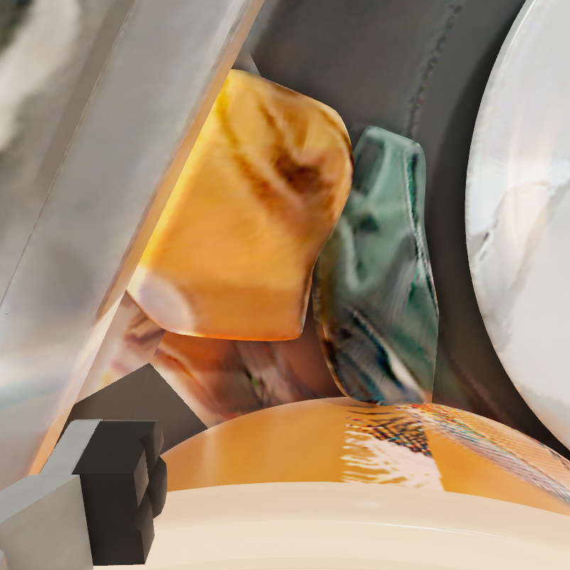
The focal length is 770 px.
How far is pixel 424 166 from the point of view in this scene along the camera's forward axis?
0.939ft

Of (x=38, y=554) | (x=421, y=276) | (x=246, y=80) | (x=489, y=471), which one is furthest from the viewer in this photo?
(x=421, y=276)

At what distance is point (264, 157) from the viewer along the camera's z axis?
257mm

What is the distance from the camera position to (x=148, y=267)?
273 mm

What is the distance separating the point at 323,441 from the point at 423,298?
7.2 centimetres

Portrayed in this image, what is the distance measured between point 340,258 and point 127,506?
0.530ft

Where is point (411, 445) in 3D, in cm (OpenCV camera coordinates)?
(4.1, 5.2, 24.8)

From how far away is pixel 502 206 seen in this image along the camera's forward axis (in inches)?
10.59

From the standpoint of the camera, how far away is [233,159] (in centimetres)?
25.8

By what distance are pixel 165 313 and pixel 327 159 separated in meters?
0.079

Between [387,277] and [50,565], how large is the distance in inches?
7.25

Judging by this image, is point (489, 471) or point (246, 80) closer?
point (489, 471)

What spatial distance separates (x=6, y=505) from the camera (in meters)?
0.114

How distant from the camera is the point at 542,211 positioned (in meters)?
0.277

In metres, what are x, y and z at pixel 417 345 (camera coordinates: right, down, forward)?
(0.050, 0.023, 0.292)

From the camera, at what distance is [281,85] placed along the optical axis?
27.2 cm

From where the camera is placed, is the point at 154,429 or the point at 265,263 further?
the point at 265,263
